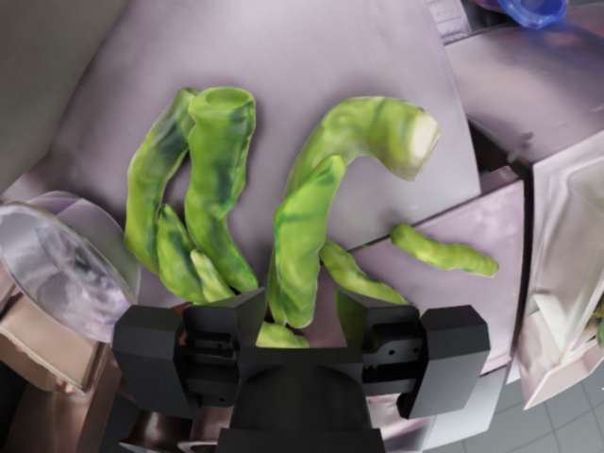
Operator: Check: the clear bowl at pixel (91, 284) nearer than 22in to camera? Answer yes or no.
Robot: Yes.
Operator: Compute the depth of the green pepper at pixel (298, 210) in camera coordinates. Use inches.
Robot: 6.8in.
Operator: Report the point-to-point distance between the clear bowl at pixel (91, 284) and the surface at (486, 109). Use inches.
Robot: 22.3in.
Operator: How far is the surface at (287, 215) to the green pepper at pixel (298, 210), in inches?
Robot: 0.3in.
